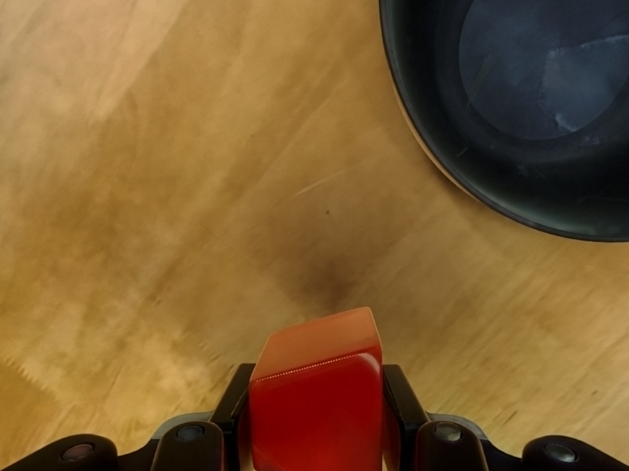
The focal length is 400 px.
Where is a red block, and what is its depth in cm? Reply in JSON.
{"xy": [293, 438], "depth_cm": 9.5}
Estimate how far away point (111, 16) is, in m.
0.193
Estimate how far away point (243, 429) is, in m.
0.092
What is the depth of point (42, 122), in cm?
20.3
